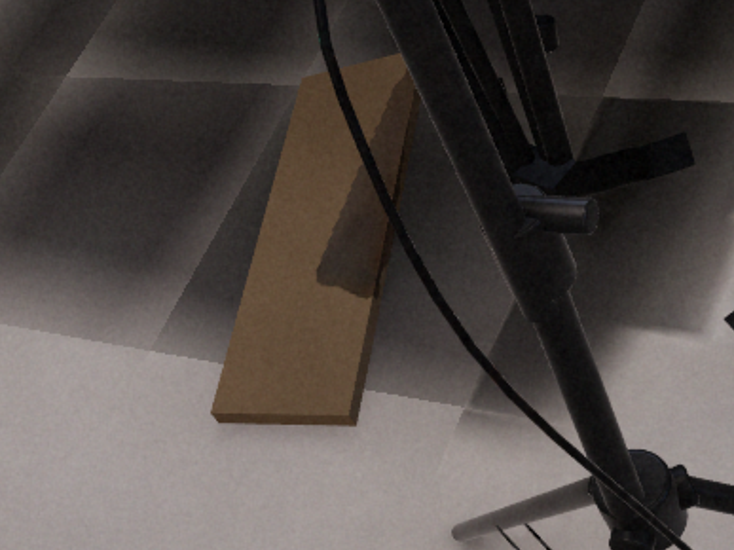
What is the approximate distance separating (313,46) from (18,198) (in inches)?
17.05

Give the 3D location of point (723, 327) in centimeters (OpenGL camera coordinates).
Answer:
(32.3, -4.8, -132.3)

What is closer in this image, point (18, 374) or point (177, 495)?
point (177, 495)

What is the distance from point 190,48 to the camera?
191.8 centimetres

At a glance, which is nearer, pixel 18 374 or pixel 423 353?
pixel 423 353

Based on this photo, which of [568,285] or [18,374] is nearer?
[568,285]

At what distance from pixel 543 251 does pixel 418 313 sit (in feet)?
2.782

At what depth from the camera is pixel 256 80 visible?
71.58 inches

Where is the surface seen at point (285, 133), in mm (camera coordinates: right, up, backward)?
(-98, 170, -1733)

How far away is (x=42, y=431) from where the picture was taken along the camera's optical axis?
5.188 ft

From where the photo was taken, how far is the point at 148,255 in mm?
1694

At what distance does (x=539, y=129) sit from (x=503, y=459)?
30.7 cm

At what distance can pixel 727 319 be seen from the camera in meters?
1.325

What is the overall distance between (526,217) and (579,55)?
1032mm

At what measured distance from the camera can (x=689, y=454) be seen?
1256 millimetres

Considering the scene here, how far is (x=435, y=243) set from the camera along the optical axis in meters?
1.526

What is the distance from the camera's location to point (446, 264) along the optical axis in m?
1.501
